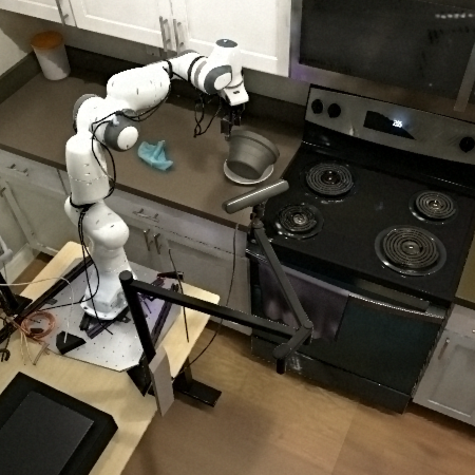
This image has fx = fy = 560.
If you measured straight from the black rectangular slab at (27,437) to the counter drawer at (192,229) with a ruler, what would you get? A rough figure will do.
Approx. 3 ft.
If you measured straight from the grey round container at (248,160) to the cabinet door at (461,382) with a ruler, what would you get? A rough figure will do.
Approx. 4 ft.
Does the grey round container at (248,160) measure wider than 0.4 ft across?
Yes.
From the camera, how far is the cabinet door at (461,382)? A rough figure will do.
Approx. 7 ft.
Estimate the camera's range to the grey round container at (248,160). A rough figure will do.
Approx. 7 ft.
